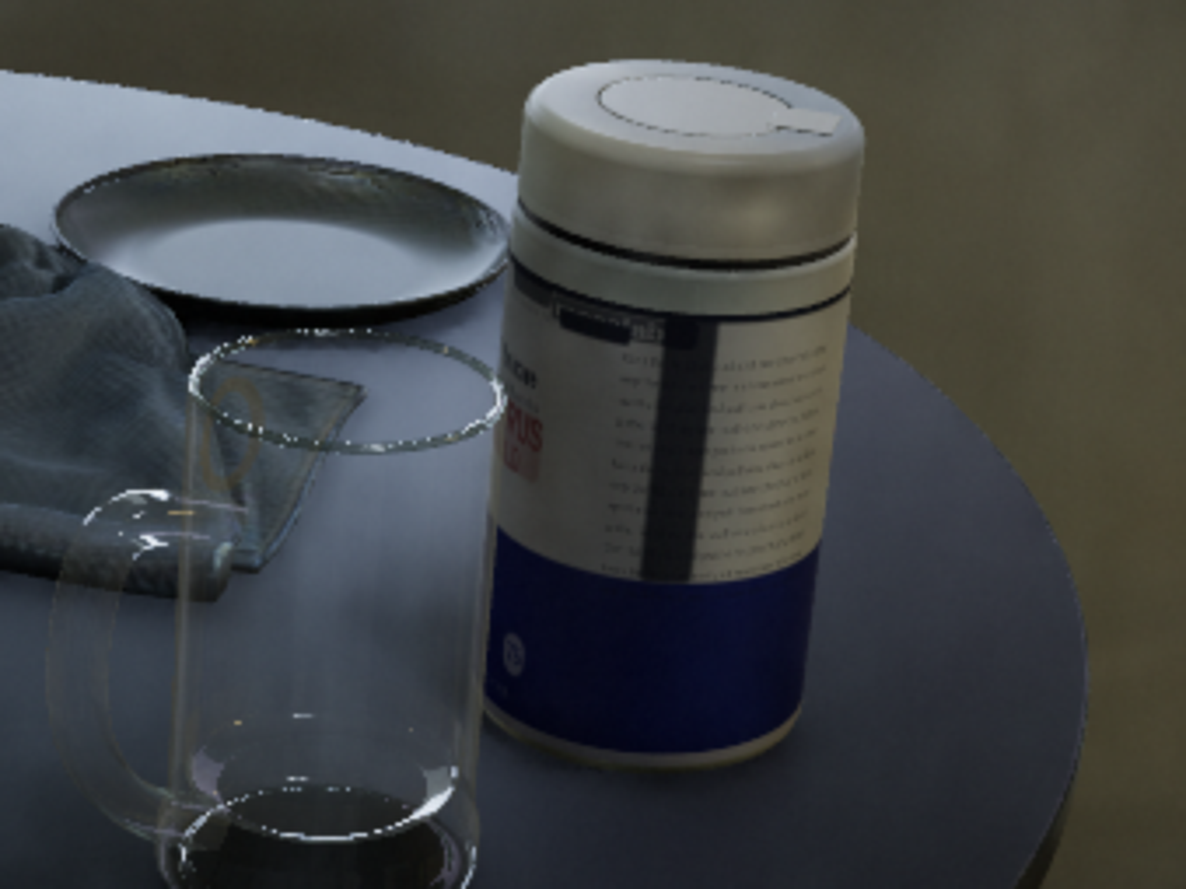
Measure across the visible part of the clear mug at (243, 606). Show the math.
Actual size ≈ 12.2 cm
Edge pixels: (56, 595), (489, 622)
Size in pixels = √((489 - 56)² + (622 - 595)²) = 434 px
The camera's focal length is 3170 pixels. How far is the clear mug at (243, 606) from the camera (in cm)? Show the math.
Distance = focal length · actual size / size in pixels = 3170 · 12.2 / 434 = 89.1 cm
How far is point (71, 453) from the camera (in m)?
1.164
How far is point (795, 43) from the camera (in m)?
1.961
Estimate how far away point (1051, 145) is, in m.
2.000
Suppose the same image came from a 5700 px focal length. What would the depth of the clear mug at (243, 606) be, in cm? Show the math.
Distance = focal length · actual size / size in pixels = 5700 · 12.2 / 434 = 160.2 cm
